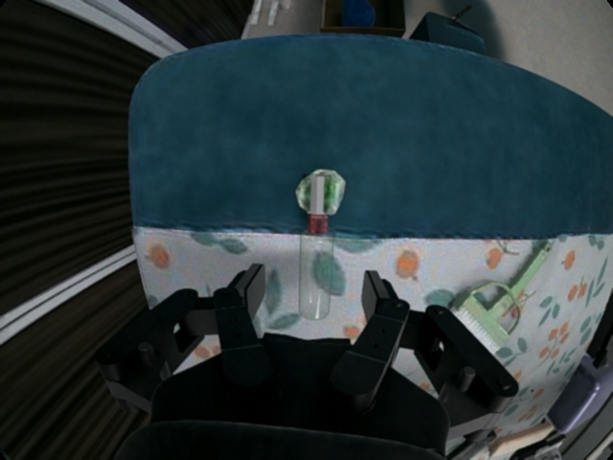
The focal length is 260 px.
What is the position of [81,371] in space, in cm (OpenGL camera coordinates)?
(-56.1, -35.3, -40.9)

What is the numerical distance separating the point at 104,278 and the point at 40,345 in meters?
0.314

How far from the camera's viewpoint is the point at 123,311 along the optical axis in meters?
0.638

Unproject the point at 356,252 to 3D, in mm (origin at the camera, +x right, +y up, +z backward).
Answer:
(43, -19, -221)

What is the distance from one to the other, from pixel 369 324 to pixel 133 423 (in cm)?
79.1

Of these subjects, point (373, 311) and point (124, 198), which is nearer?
point (373, 311)

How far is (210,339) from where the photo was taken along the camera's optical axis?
0.257m

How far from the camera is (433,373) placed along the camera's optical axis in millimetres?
86

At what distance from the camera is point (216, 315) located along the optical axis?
3.33 inches

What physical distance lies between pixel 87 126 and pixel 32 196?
6.82 inches

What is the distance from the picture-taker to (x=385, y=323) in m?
0.084

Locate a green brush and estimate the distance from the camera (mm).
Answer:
(480, 319), 214 mm

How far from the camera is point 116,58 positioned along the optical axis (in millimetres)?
320

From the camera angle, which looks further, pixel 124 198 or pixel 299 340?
pixel 124 198

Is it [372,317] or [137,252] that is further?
[137,252]

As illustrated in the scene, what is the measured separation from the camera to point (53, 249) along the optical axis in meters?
0.386

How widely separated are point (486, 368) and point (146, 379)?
0.359 feet

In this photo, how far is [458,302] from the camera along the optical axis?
8.64 inches
